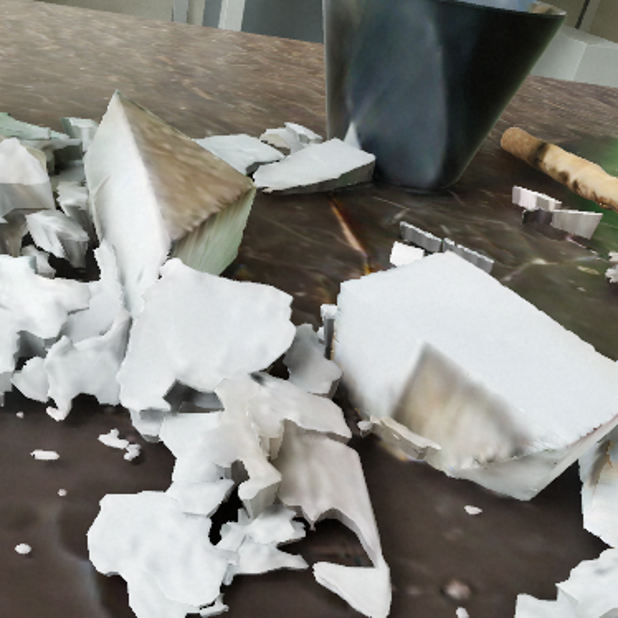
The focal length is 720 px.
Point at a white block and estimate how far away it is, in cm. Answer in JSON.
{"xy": [461, 323], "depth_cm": 14.1}
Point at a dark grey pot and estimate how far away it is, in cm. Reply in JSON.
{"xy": [438, 101], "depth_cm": 26.5}
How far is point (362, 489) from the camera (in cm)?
12.7
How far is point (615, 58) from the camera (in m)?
1.453
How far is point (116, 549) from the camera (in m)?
0.113
